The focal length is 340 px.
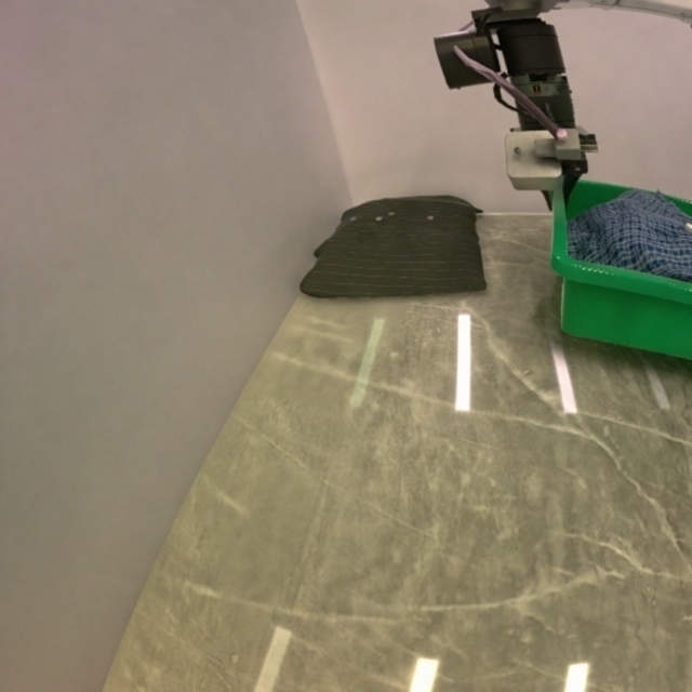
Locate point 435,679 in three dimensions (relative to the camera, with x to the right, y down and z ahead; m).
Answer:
(0.048, 0.180, 0.117)

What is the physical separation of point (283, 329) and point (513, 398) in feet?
0.828

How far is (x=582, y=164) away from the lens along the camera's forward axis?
21.0 cm

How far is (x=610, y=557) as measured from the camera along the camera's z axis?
5.30 inches

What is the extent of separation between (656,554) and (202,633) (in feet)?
0.977

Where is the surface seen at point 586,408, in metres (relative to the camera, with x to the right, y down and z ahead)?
(0.186, 0.048, 0.216)

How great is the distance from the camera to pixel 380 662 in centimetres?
13.2

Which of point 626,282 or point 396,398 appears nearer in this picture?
point 626,282

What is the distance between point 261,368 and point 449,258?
24.6cm

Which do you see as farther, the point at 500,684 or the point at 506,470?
the point at 506,470

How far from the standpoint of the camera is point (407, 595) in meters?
0.160

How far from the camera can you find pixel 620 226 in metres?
0.186

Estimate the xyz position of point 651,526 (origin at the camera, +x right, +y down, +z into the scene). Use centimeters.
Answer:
(19.7, 11.6, 13.5)

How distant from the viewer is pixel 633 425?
0.190 m

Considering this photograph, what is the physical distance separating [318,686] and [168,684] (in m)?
0.109

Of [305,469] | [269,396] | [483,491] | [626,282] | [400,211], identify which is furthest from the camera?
[400,211]

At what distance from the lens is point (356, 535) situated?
197 millimetres

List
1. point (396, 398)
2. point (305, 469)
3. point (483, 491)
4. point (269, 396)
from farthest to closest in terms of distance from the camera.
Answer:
point (269, 396)
point (396, 398)
point (305, 469)
point (483, 491)

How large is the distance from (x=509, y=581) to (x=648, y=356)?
23.5cm

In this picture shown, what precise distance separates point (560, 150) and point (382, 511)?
0.269 meters

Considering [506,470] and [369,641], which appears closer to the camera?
[369,641]

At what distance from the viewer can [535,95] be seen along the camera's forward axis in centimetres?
20.7

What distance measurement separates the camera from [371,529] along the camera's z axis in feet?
0.649
